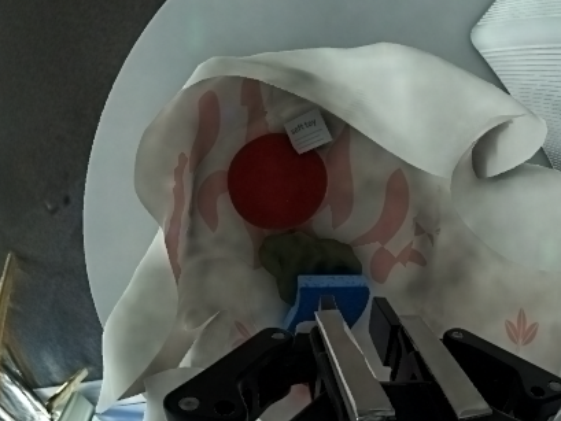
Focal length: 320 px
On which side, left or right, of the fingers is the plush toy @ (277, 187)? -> left
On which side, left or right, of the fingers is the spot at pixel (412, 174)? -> right
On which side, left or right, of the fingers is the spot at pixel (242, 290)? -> left
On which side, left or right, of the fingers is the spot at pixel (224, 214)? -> left
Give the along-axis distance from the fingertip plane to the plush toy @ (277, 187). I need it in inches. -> about 2.0 in
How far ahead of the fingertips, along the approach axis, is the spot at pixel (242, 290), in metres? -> about 0.135 m
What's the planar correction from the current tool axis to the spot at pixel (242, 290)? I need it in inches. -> 3.2 in to the left, then 1.6 in down
